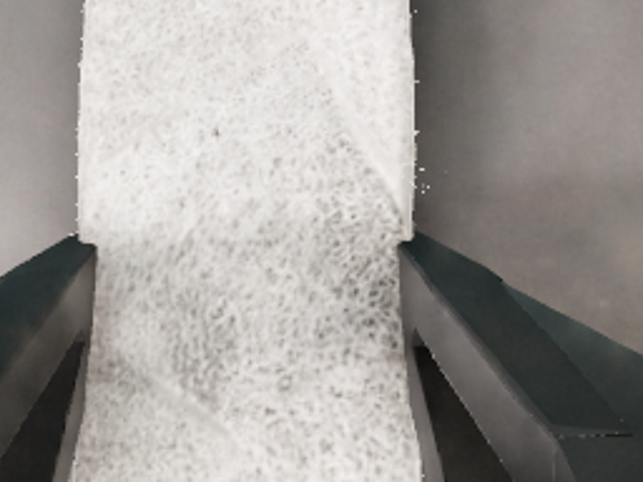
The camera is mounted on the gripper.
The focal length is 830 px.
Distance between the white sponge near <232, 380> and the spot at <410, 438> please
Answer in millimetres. Roughly 31mm.
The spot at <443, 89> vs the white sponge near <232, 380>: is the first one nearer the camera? No.
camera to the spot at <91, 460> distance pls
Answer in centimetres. Roughly 13.8cm.
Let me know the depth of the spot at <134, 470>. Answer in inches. Roughly 5.4in.
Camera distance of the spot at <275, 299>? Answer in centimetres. Roughly 14.1cm.
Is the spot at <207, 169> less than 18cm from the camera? Yes.
